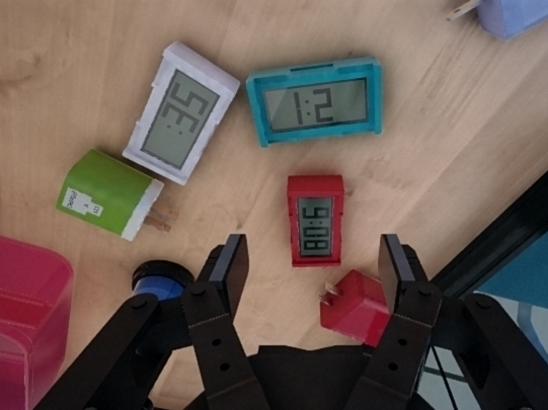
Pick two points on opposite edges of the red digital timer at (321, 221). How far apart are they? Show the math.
Real span: about 3.2 cm
Edges: (289, 221), (341, 221)
Span in pixels = 341 - 289 = 52 px
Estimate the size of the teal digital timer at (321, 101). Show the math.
Real span: about 6.2 cm
Edges: (252, 110), (381, 94)
Span in pixels = sqrt((381 - 252)^2 + (110 - 94)^2) = 130 px
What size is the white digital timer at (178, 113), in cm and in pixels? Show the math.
Real span: about 6.4 cm
Edges: (151, 169), (206, 59)
Span in pixels = sqrt((206 - 151)^2 + (169 - 59)^2) = 123 px
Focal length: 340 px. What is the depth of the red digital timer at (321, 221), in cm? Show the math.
Distance = focal length * real span / span in pixels = 340 * 3.2 / 52 = 20.9 cm
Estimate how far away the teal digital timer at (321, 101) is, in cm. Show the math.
Distance = focal length * real span / span in pixels = 340 * 6.2 / 130 = 16.2 cm
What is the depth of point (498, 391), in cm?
9.8
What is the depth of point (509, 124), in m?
0.19
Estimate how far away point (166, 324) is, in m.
0.12
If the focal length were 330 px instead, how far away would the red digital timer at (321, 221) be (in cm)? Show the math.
Distance = focal length * real span / span in pixels = 330 * 3.2 / 52 = 20.3 cm
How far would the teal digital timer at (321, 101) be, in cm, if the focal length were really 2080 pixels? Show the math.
Distance = focal length * real span / span in pixels = 2080 * 6.2 / 130 = 99.2 cm
